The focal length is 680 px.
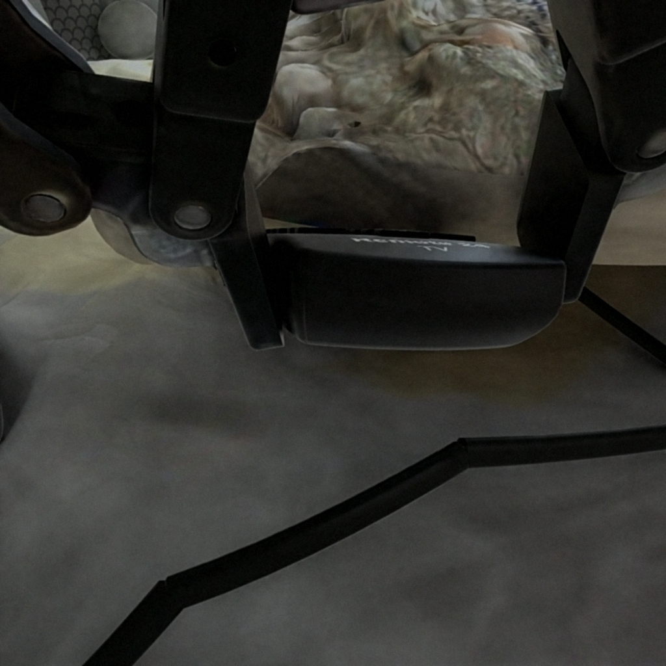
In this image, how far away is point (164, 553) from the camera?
15.7 cm

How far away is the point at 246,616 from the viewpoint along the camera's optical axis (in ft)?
0.450

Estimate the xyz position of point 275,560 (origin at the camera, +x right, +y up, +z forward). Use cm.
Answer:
(-0.8, -3.2, 9.5)

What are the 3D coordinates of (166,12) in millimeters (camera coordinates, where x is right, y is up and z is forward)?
(-17, 32, 67)

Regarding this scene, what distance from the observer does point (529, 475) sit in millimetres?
175

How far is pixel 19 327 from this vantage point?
0.796ft

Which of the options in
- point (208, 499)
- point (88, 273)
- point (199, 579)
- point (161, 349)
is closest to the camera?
point (199, 579)

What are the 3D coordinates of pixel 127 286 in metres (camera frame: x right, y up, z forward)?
(-0.084, 0.019, 0.277)

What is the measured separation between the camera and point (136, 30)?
1498mm

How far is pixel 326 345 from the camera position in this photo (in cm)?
12.2

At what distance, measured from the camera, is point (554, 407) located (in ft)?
0.663

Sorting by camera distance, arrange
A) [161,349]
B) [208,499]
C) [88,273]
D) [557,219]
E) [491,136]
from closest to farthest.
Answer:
[557,219] < [491,136] < [208,499] < [161,349] < [88,273]

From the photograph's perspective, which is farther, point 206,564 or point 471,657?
point 471,657

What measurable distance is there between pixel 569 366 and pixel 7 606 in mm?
173

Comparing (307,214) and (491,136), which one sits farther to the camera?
(307,214)

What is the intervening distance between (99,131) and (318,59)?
3.95 inches

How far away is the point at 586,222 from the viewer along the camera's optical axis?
112 millimetres

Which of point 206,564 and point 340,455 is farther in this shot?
point 340,455

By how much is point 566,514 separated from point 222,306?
6.17 inches

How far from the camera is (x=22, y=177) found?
8.5 centimetres

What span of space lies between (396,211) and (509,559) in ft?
0.283

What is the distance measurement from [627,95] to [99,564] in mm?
141

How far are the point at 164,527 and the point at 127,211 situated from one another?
92mm
